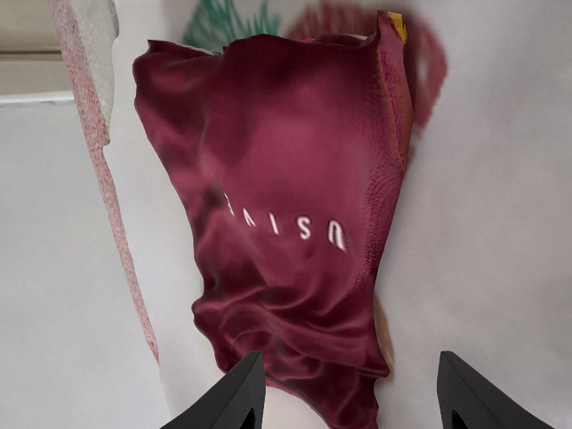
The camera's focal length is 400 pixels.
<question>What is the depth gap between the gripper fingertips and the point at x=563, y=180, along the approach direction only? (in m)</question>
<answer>It's 0.03 metres.</answer>
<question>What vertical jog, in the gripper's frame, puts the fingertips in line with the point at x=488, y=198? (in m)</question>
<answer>The gripper should go 0.04 metres up.</answer>
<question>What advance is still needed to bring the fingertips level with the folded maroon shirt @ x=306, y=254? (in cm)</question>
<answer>6 centimetres along the approach axis.</answer>
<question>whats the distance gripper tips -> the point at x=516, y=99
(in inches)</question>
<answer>My estimate: 4 inches.</answer>
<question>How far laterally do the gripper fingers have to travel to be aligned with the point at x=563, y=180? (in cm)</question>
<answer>Roughly 6 centimetres to the right.</answer>
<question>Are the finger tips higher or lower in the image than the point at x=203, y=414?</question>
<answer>The finger tips are higher in the image.</answer>
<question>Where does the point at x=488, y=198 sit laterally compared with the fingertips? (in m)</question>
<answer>0.04 metres to the right, more or less.</answer>
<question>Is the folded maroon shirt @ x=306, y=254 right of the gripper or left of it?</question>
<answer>The answer is left.</answer>
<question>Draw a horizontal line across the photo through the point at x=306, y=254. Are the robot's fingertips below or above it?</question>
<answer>The robot's fingertips appear below the point at x=306, y=254 in the photo.</answer>
